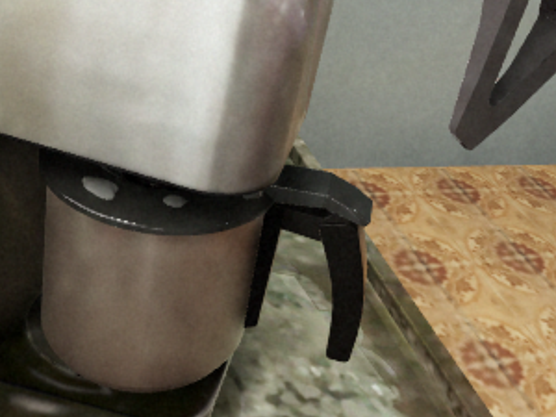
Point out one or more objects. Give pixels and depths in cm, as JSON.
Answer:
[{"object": "steel coffee jug", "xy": [112, 234], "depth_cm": 34.6}]

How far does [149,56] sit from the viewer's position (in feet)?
0.918

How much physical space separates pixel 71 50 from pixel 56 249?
0.423 ft

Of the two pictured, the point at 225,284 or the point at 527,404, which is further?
the point at 527,404

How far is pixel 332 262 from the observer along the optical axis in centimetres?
39.1

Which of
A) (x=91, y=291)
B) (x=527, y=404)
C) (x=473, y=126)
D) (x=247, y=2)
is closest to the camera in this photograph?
(x=473, y=126)

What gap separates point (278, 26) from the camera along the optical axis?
271mm

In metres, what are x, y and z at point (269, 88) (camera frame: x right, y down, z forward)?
(-0.003, -0.051, 0.287)

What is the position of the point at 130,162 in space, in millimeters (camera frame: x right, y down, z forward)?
(-65, -21, 308)

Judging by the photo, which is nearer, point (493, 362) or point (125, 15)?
point (125, 15)

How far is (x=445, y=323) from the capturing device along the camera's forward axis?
1.986m

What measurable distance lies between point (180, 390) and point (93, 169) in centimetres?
15.0

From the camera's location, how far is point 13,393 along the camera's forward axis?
0.406 meters

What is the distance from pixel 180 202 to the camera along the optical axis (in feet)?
1.133

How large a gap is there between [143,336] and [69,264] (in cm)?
5.6

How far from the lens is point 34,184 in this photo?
40.5 cm

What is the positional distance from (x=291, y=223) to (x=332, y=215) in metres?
0.024

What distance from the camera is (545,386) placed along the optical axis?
6.039ft
